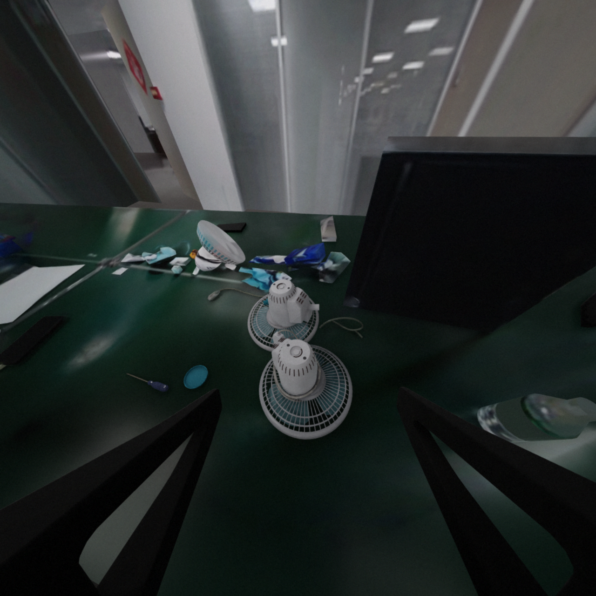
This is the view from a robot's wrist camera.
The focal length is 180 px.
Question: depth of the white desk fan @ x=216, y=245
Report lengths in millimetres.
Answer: Its depth is about 614 mm.

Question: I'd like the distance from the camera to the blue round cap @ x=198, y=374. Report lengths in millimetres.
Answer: It's roughly 467 mm from the lens.

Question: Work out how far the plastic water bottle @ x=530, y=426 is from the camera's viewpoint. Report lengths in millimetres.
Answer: The camera is 297 mm from the plastic water bottle @ x=530, y=426.

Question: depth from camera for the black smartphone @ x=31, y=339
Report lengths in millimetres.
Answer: The camera is 539 mm from the black smartphone @ x=31, y=339.

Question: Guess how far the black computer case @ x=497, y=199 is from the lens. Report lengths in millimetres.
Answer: About 309 mm.

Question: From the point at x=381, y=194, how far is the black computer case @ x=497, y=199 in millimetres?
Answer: Roughly 193 mm.

